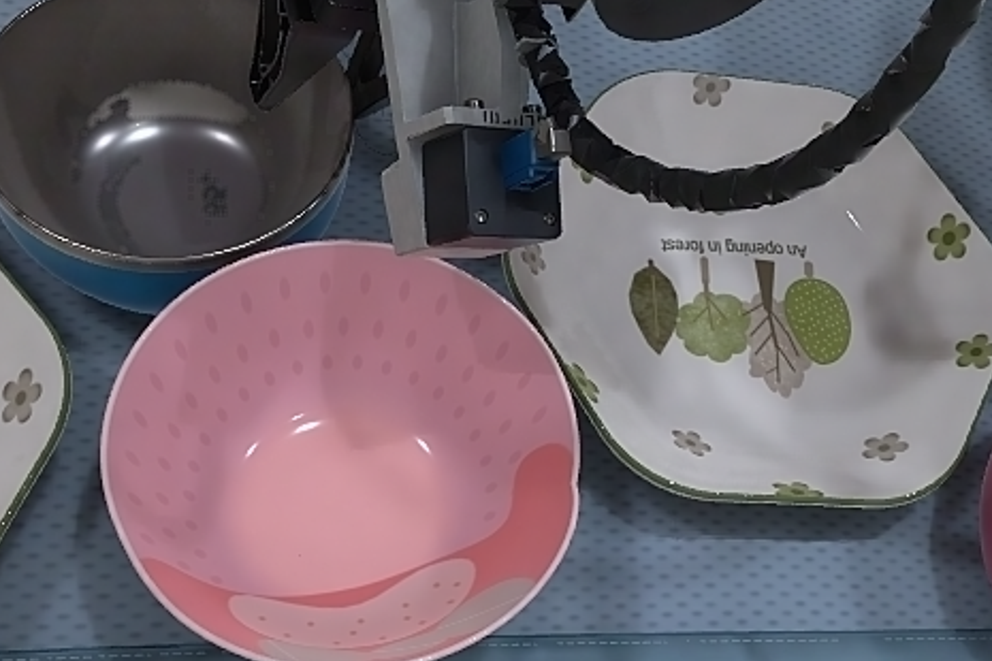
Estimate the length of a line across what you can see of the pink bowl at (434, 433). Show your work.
True span ≈ 13.7 cm
Edge pixels: (100, 457), (579, 457)
Span in pixels = 579 − 100 = 479 px
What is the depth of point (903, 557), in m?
0.496
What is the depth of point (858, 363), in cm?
52.9
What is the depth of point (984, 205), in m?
0.591
